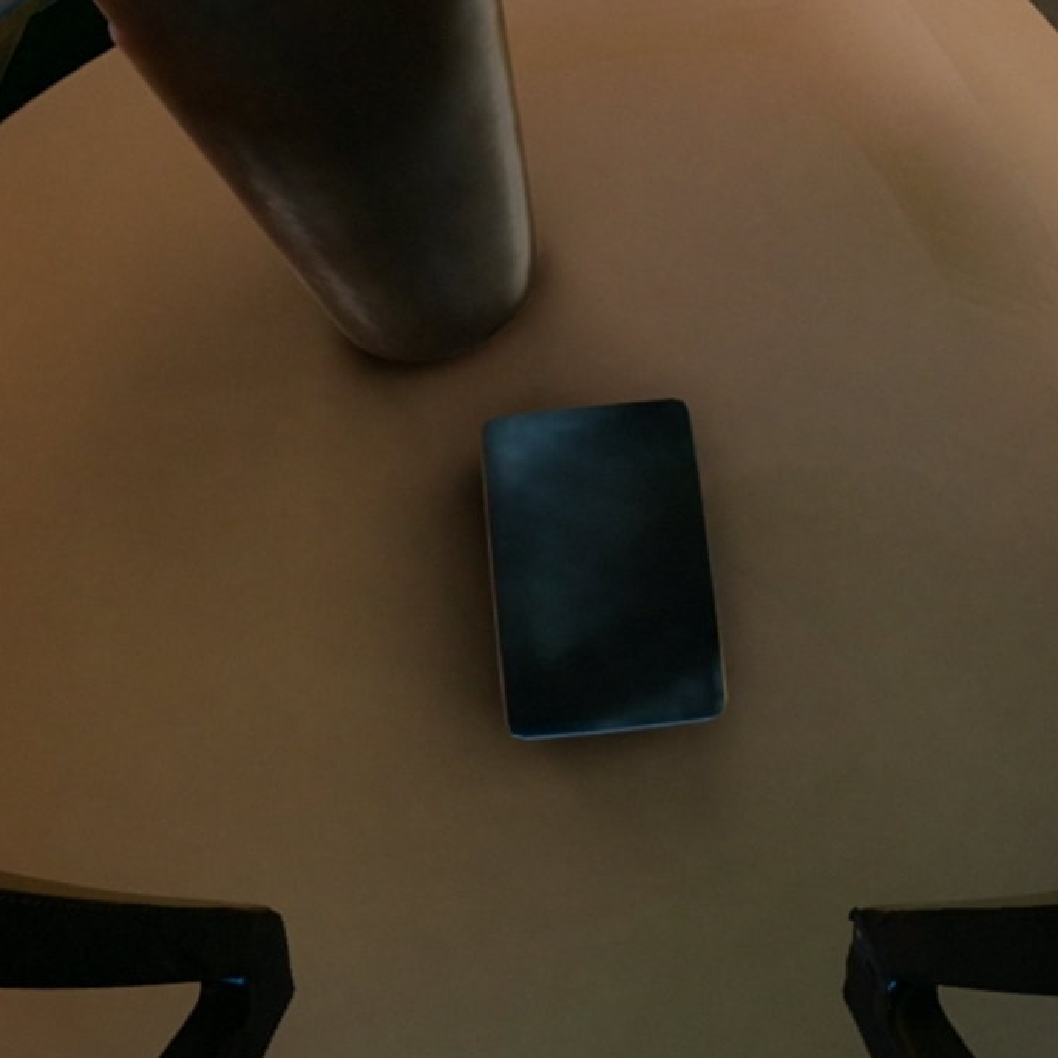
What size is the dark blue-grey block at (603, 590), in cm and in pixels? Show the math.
Real size ≈ 7.9 cm
Opposite edges: (584, 406), (618, 730)
Apparent size = √((618 − 584)² + (730 − 406)²) = 326 px
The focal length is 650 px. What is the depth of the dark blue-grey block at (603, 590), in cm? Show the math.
Depth = focal length × real size / apparent size = 650 × 7.9 / 326 = 15.8 cm
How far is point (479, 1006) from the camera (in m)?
0.170
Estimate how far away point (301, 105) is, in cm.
8.3
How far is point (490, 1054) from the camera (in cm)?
16.8
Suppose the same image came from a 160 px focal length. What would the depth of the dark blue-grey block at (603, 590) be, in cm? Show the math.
Depth = focal length × real size / apparent size = 160 × 7.9 / 326 = 3.9 cm
